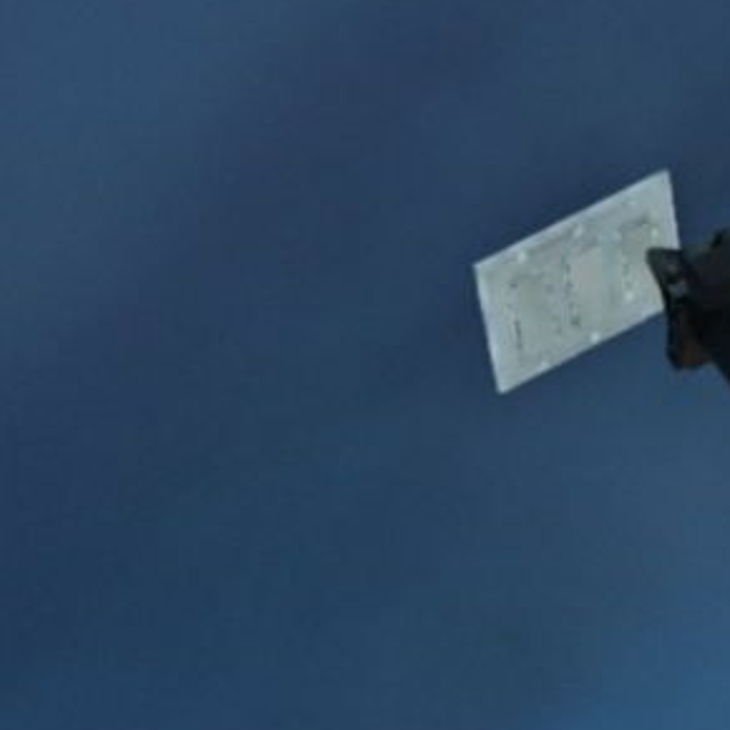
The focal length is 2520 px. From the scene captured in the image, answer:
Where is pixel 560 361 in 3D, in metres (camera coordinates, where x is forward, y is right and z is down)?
(1.810, 0.140, -0.003)

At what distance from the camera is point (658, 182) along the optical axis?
1.776 meters

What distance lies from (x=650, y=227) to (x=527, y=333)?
4.57 inches

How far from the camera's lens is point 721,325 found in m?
1.628

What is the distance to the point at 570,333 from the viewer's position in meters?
1.802

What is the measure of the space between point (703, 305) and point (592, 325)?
244 mm

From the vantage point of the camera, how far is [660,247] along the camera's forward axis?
1731 mm

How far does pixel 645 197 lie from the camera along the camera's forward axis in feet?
5.825

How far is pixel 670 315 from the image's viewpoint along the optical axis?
5.449 ft

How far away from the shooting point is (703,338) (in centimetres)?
164.2

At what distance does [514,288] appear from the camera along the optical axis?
175.1cm

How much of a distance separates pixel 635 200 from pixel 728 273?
0.745 feet

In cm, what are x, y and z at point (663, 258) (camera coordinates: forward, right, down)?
(170.5, 20.2, -7.2)

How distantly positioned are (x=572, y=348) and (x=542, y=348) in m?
0.034
